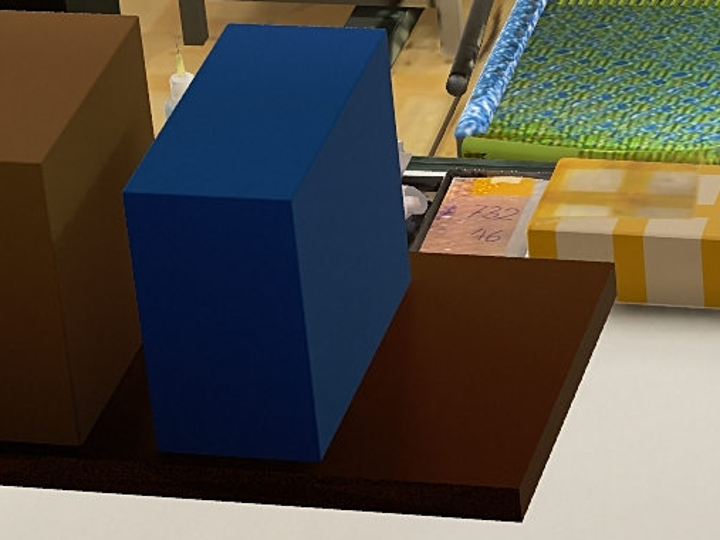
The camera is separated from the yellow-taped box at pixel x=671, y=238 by 3.27 m.
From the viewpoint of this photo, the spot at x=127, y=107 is 2.02 m away.
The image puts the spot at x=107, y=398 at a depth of 2.02 m.
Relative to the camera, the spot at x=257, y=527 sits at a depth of 3.09 m.
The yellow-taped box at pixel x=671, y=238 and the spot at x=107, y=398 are 1.30 m apart.
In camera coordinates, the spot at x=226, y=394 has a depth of 1.95 m.
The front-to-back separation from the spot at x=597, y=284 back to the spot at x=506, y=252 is 1.30 m.
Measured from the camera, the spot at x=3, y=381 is 1.98 m away.
